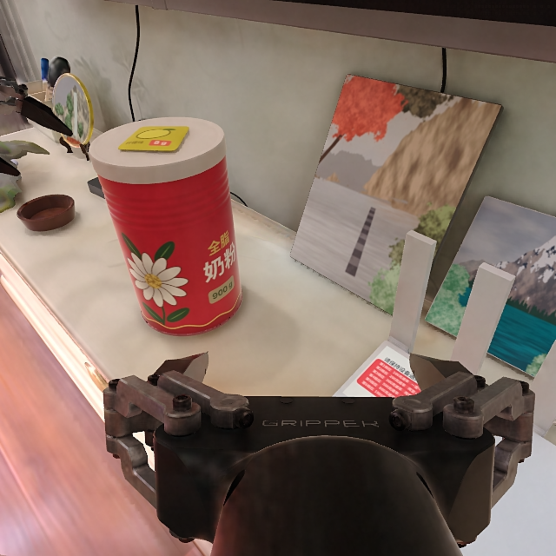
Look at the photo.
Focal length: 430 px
sideways offset of the large landscape picture board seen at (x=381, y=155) from fingertips: Right: 10 cm
the red milk tin seen at (x=204, y=285) approach depth from the fingertips: 23 cm
planar TCP move to point (x=507, y=268): Right: 22 cm; up: 2 cm
